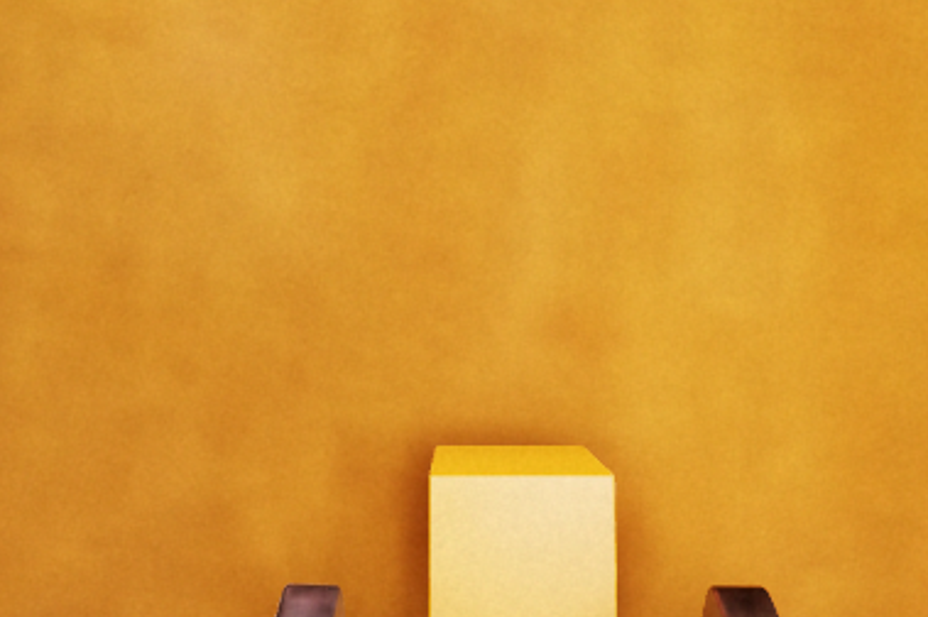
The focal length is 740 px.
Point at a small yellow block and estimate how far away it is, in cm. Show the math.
Location: (493, 515)
Edges: (429, 555), (616, 555)
Apparent size = 616 - 429 = 187 px
Actual size: about 2.5 cm
Distance = focal length * actual size / apparent size = 740 * 2.5 / 187 = 9.9 cm
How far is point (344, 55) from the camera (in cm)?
13.1
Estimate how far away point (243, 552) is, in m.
0.125
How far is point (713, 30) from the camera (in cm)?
13.1
